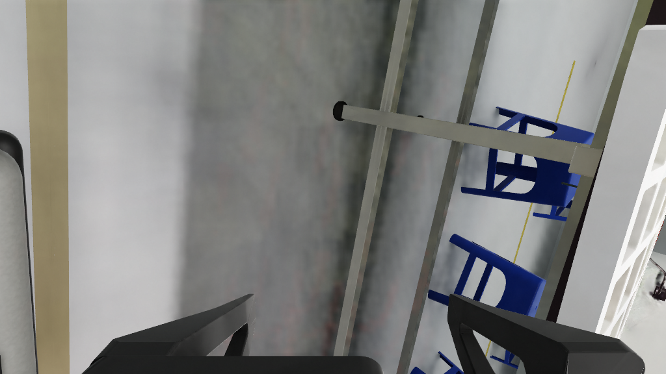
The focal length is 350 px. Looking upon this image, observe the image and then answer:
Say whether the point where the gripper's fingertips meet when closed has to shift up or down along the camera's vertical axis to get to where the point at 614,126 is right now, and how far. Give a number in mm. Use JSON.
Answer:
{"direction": "up", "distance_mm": 90}

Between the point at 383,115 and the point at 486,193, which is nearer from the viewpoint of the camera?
the point at 383,115

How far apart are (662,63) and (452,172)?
113.8cm

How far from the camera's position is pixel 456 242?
1.90 m

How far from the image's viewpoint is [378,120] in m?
0.95

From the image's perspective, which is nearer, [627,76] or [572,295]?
[627,76]

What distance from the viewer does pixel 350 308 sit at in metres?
1.07

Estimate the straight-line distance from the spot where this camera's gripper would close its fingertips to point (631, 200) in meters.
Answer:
0.17

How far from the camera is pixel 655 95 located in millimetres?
189

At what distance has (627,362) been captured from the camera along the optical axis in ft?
0.28

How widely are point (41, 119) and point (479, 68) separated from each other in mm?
1199

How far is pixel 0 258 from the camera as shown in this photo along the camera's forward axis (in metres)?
0.45

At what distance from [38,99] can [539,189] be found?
1.74 meters

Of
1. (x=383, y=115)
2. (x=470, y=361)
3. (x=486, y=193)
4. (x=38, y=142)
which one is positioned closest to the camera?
(x=470, y=361)

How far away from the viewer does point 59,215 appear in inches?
25.81

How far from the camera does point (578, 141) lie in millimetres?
1503

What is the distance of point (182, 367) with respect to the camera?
0.08m

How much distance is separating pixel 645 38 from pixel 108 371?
0.27m

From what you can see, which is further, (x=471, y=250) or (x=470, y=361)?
(x=471, y=250)

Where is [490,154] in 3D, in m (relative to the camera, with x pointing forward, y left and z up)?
(1.663, -0.737, 0.151)

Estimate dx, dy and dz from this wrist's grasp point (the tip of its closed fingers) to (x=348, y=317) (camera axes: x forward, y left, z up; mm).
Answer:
(912, -38, -342)

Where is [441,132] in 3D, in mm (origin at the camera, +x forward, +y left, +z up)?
(829, -253, 127)

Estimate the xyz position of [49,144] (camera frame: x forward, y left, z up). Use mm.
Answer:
(617, 494, 74)

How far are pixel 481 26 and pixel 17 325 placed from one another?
1383 mm

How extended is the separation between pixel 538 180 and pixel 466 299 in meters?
1.67

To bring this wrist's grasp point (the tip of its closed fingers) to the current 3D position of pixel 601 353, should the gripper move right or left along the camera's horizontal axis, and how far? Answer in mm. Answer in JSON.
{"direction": "right", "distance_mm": 57}

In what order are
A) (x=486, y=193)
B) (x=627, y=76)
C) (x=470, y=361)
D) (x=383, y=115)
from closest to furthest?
(x=470, y=361) → (x=627, y=76) → (x=383, y=115) → (x=486, y=193)
